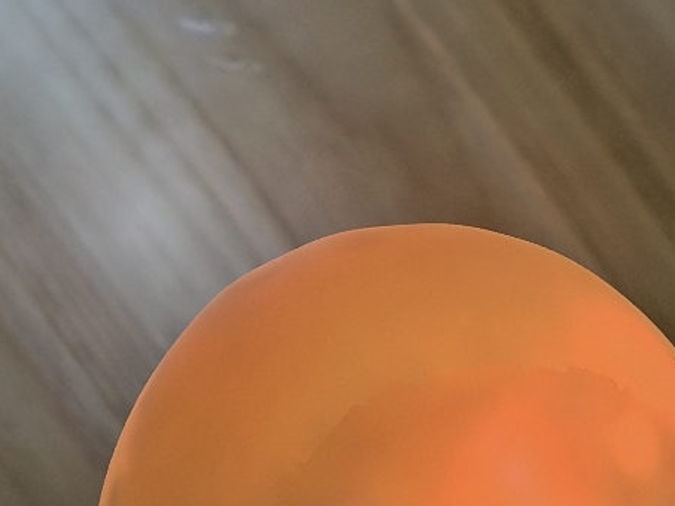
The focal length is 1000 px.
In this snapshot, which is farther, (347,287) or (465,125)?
(465,125)

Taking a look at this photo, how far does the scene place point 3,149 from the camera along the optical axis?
0.164 meters

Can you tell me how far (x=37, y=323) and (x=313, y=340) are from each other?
8.1cm

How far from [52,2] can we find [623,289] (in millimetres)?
102

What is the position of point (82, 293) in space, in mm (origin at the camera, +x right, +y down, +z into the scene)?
(-41, 7, 165)

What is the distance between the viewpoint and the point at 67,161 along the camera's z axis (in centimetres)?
16.3

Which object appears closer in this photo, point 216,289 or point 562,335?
point 562,335

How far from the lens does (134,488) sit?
0.340 ft

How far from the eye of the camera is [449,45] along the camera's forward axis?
157 millimetres

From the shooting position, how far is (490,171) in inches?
6.22

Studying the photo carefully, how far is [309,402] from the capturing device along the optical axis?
9.5cm

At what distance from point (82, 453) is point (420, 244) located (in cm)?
8.4

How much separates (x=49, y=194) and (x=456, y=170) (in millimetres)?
65

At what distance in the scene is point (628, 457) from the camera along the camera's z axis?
93 millimetres

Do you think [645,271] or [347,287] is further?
[645,271]

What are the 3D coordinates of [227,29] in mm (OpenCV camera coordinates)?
(-17, -35, 159)

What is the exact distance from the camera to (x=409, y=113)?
0.158 metres

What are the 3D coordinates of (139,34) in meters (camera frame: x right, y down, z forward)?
(-0.031, -0.035, 0.160)

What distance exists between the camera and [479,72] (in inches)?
6.17
